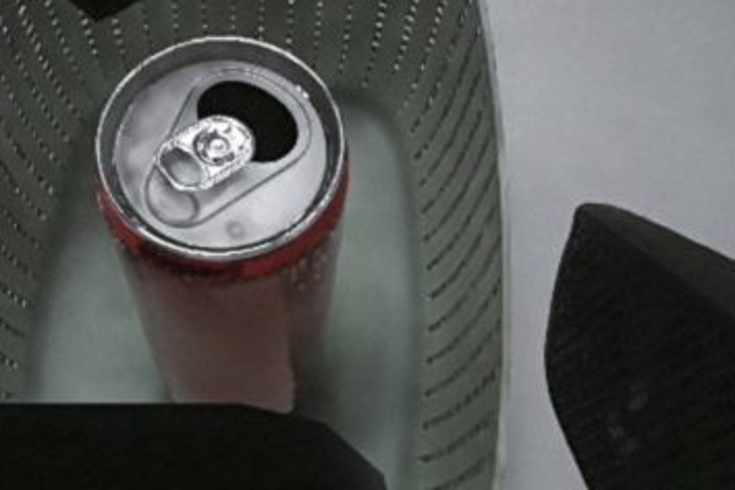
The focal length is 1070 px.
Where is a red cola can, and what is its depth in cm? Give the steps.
Position in the image: (252, 243)
Opposite edges: (102, 208), (342, 233)
Span in pixels = sqrt((342 - 102)^2 + (233 - 208)^2) = 241 px
Real span: about 5.4 cm
Depth = focal length * real span / span in pixels = 1070 * 5.4 / 241 = 24.0 cm
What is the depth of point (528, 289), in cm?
38.4
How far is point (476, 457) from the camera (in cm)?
27.6
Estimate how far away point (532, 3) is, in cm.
44.8
